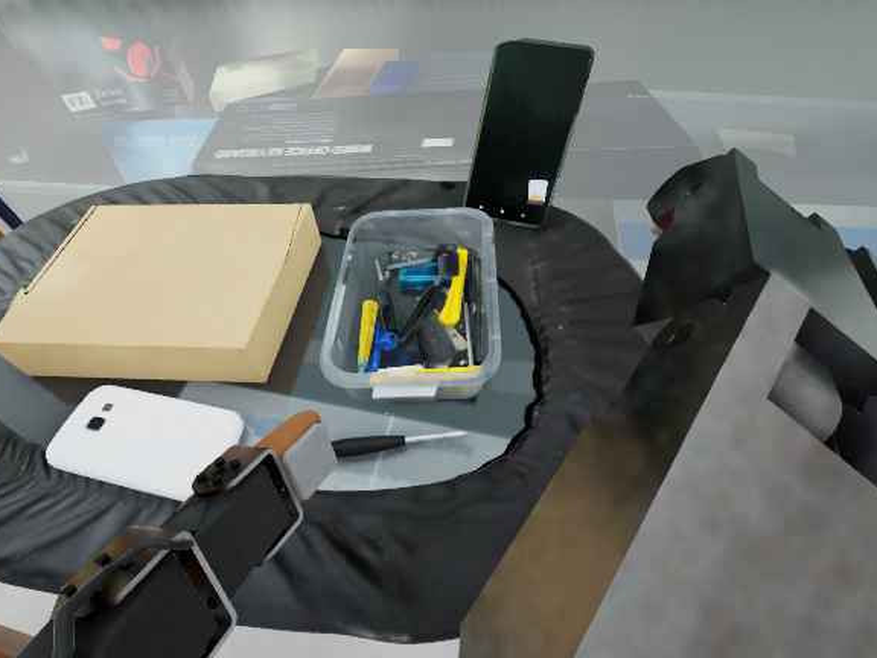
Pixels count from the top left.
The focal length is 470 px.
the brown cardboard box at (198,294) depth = 14 in
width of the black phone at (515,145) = 3 in
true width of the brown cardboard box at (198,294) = 8 in
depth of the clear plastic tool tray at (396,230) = 16 in
